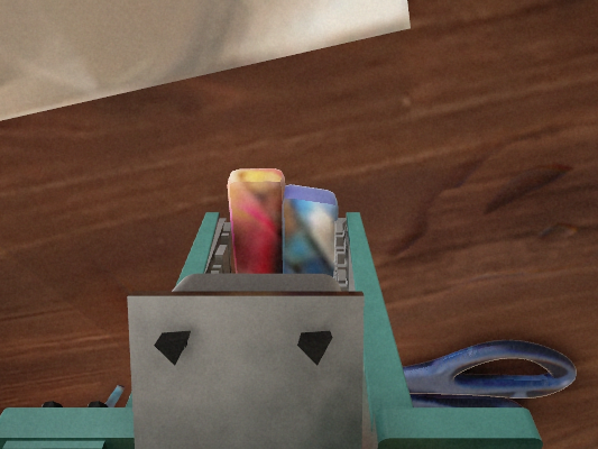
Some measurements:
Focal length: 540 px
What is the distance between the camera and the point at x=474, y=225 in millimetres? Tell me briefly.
The depth of the point at x=474, y=225 is 258 millimetres.
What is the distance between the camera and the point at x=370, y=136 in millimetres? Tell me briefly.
The depth of the point at x=370, y=136 is 236 millimetres.
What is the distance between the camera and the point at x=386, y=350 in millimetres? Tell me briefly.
The depth of the point at x=386, y=350 is 113 millimetres.
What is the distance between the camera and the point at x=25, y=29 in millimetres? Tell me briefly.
The depth of the point at x=25, y=29 is 213 millimetres.
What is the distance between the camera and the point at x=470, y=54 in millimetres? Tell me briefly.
The depth of the point at x=470, y=54 is 216 millimetres.
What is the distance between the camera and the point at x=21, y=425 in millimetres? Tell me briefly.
The depth of the point at x=21, y=425 is 91 millimetres.
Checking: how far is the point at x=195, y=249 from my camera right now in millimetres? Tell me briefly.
Relative to the camera, the point at x=195, y=249 sits at a depth of 145 millimetres.
